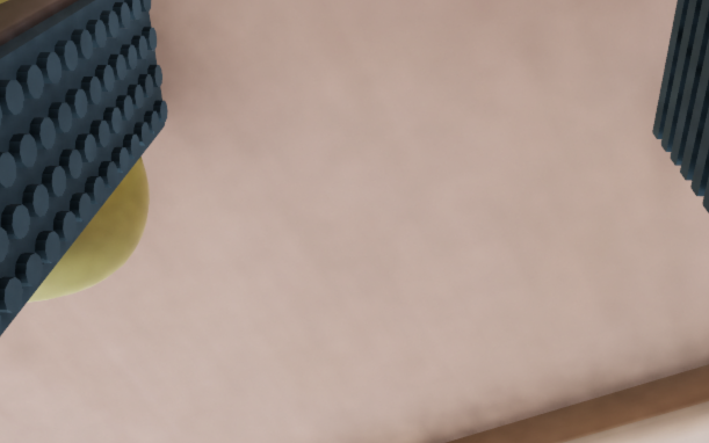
pixel (590, 346) compared to pixel (326, 64), nearer:
Pixel (326, 64)
depth of pixel (222, 326):
9 in
viewer distance to pixel (333, 319):
9 in
pixel (337, 370) distance from viewpoint:
9 in
